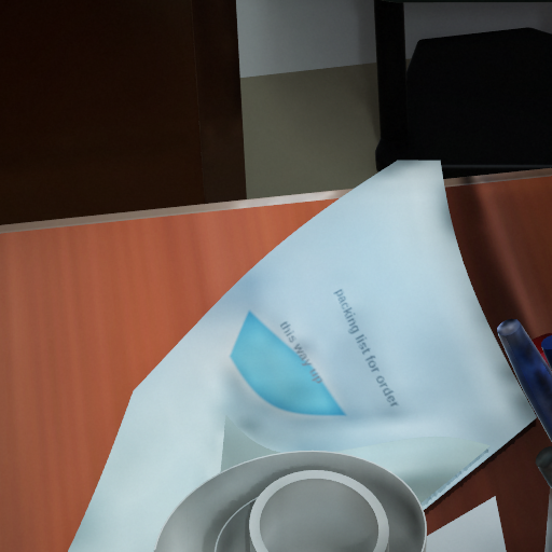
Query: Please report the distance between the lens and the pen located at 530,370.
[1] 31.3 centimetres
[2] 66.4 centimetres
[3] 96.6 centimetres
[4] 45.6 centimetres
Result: 2
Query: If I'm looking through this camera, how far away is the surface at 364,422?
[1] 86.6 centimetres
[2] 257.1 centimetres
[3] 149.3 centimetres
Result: 1
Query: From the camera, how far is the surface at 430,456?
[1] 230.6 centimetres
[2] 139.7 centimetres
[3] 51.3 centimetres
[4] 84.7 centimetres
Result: 4
